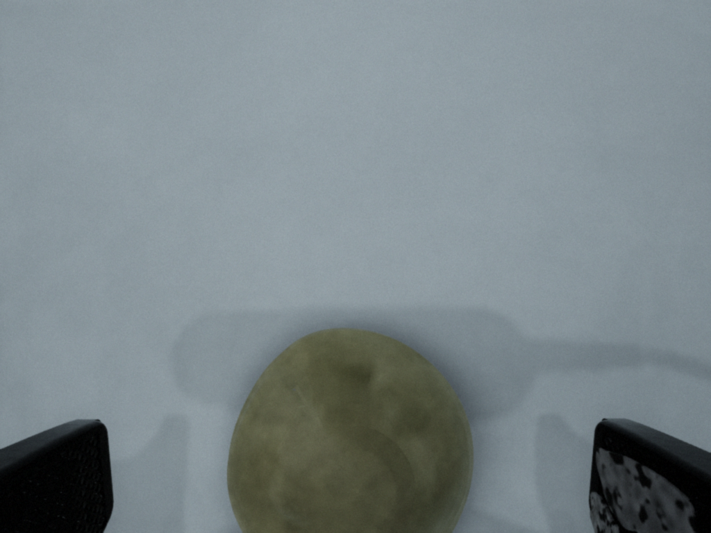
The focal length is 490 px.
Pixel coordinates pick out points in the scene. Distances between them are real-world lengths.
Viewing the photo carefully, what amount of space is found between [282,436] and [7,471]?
4.7 centimetres

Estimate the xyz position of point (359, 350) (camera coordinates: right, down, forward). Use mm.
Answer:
(1, 20, 115)

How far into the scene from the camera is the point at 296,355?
0.120m

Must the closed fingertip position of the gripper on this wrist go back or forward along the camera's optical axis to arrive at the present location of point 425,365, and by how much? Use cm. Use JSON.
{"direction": "forward", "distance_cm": 2.1}

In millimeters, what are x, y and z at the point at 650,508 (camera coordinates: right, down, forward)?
(48, 39, 78)

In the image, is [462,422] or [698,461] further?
[462,422]

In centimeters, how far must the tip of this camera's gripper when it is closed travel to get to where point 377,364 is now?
2.2

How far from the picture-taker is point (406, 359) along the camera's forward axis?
0.117 m

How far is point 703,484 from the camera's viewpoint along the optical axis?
68mm

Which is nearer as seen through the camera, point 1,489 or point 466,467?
point 1,489

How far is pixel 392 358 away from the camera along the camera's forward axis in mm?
115

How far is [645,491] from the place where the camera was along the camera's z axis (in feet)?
0.261

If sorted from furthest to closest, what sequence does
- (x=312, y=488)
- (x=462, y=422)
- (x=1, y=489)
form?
(x=462, y=422) → (x=312, y=488) → (x=1, y=489)

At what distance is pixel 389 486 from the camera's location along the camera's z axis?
0.298ft

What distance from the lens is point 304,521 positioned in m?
0.094

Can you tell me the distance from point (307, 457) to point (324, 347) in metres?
0.029

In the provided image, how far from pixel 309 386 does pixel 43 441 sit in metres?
0.050

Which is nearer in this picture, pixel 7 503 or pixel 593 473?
pixel 7 503

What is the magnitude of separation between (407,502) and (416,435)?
1.3 centimetres

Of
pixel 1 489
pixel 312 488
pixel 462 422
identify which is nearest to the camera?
pixel 1 489

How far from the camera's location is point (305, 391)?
0.108 m

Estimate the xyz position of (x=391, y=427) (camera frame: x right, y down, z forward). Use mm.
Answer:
(7, 32, 97)

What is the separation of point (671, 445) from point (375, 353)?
5.9 cm

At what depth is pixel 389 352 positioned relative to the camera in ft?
0.384

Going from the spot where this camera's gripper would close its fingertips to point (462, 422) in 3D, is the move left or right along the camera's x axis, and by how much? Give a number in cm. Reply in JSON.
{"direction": "right", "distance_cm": 2.6}

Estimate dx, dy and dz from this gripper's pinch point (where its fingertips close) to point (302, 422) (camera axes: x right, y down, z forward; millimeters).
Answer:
(-10, -7, 2)

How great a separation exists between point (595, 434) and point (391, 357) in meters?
0.045
